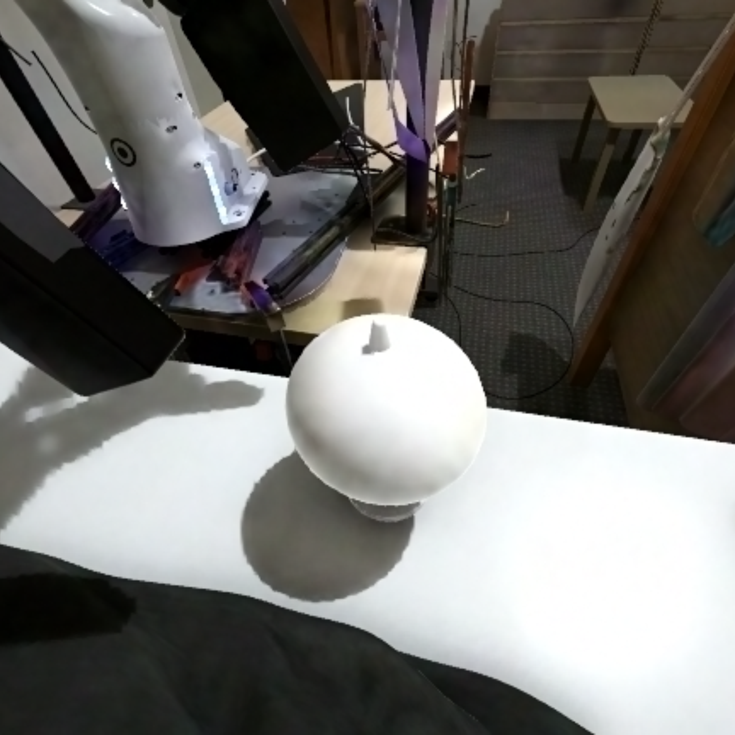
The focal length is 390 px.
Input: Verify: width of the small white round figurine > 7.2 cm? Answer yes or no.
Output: No.
